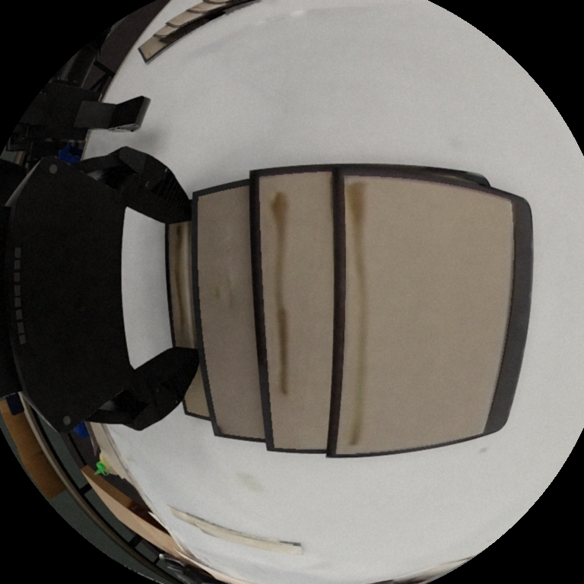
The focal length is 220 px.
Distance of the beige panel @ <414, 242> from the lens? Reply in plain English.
It's 10.4 centimetres away.
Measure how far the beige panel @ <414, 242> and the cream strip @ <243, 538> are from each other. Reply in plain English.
Just about 41.7 centimetres.
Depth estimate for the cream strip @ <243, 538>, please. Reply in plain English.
About 17.3 centimetres from the camera.
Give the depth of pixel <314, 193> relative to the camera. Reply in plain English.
I'd say 11.3 centimetres.
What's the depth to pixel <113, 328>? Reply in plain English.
6.1 centimetres from the camera.
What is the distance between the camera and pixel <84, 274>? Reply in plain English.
The depth is 4.8 centimetres.
